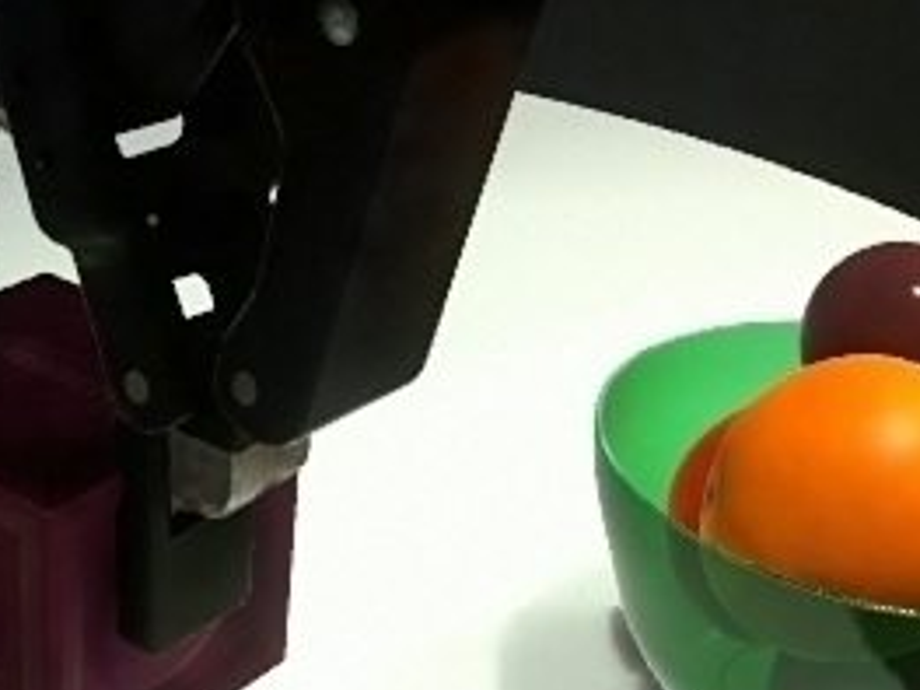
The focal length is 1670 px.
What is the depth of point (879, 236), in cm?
79.4
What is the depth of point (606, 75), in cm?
161.9
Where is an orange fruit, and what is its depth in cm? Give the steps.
Pixel: (830, 439)
Edges: (837, 595), (903, 361)
Size in pixels = sqrt((903 - 837)^2 + (595 - 361)^2) = 243 px
Real size: about 5.6 cm
Depth = focal length * real size / size in pixels = 1670 * 5.6 / 243 = 38.5 cm
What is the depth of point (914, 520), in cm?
36.1
